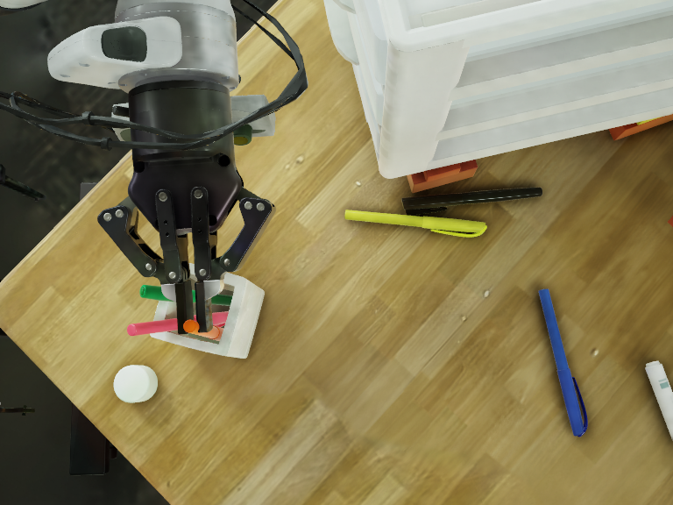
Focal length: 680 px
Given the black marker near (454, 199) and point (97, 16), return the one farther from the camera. point (97, 16)
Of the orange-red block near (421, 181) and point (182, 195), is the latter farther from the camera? no
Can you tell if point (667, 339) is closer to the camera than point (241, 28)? yes
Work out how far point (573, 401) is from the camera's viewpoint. Maybe 24.5 inches.
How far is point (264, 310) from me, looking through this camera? I'd estimate 26.1 inches.
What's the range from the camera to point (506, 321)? Its depth is about 25.6 inches.
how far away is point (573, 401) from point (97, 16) ~54.6 inches
